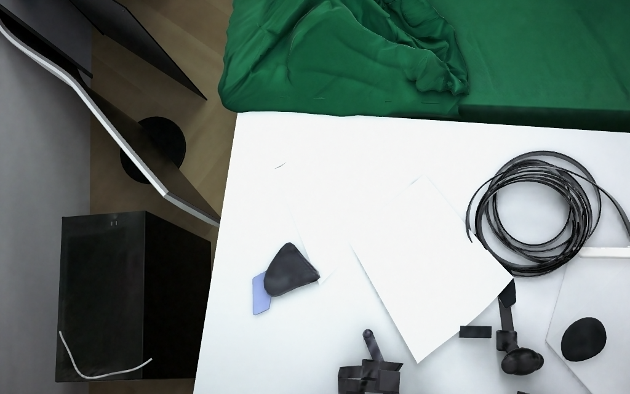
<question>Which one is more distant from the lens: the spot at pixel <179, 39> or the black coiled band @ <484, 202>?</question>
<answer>the spot at pixel <179, 39></answer>
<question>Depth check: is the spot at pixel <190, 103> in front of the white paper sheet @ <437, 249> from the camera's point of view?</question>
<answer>no</answer>
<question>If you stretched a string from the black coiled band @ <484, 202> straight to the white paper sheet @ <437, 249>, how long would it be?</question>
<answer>0.4 feet</answer>
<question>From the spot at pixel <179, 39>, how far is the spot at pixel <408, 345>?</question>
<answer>4.9 feet</answer>
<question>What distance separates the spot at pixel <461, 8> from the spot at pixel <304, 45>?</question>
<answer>1.0 feet</answer>
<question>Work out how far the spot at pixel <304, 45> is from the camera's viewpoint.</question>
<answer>5.0 feet</answer>
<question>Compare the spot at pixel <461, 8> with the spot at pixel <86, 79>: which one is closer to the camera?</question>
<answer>the spot at pixel <461, 8></answer>
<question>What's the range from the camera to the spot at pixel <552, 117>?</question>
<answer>4.9 feet</answer>
